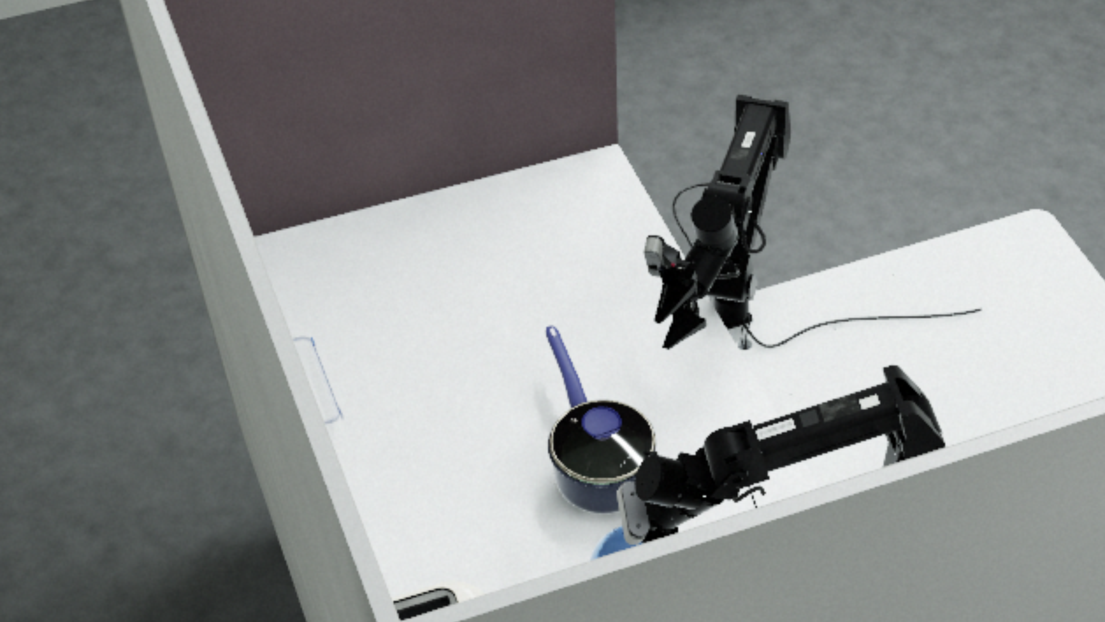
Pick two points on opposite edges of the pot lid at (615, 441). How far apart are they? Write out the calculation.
Physical span: about 15.7 cm
Opposite edges: (549, 441), (654, 441)
Span in pixels = 654 - 549 = 105 px
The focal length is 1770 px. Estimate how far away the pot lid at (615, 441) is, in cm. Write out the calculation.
Depth = focal length * physical span / span in pixels = 1770 * 15.7 / 105 = 264.7 cm
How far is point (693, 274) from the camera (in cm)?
264.1
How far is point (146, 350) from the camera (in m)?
3.89
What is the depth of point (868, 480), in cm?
146.4
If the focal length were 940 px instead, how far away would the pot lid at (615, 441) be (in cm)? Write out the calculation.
Depth = focal length * physical span / span in pixels = 940 * 15.7 / 105 = 140.6 cm
